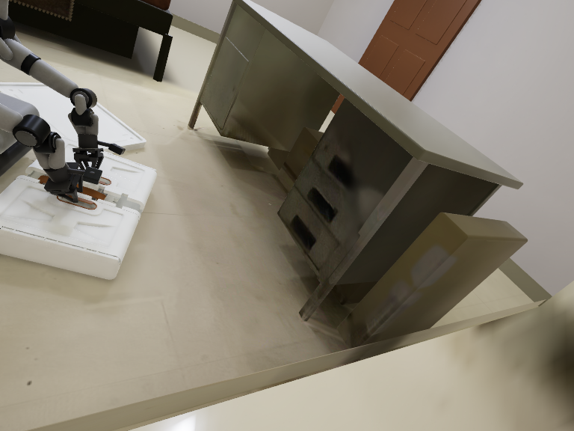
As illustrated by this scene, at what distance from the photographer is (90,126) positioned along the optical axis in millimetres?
1111

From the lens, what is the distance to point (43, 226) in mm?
954

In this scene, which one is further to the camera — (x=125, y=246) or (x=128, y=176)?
(x=128, y=176)

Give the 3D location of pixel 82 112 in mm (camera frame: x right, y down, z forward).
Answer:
(-634, -319, 1077)

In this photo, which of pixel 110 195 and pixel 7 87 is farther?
pixel 7 87

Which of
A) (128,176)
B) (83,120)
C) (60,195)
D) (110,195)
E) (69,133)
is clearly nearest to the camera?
(60,195)

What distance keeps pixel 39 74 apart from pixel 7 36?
125 millimetres

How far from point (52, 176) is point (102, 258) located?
10.31 inches

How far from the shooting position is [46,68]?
3.426ft

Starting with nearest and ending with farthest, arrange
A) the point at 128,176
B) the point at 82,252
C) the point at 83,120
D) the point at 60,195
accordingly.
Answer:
the point at 82,252
the point at 60,195
the point at 83,120
the point at 128,176

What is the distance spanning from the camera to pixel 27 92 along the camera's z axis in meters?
1.518

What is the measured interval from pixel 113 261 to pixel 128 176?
17.06 inches

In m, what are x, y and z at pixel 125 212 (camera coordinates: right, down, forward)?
(-0.527, -0.009, 1.134)

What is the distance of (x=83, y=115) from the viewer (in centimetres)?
107.8

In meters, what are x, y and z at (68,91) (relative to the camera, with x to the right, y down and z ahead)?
(-0.675, -0.382, 1.072)

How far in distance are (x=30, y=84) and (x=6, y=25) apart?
67.9cm

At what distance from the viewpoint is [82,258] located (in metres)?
0.965

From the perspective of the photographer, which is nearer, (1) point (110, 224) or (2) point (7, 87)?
(1) point (110, 224)

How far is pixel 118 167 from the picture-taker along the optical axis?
1.304 metres

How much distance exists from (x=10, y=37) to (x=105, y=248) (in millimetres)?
687

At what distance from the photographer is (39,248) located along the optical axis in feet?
3.051

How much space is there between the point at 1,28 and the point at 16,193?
46.4 centimetres

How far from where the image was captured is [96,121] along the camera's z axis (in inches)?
43.79
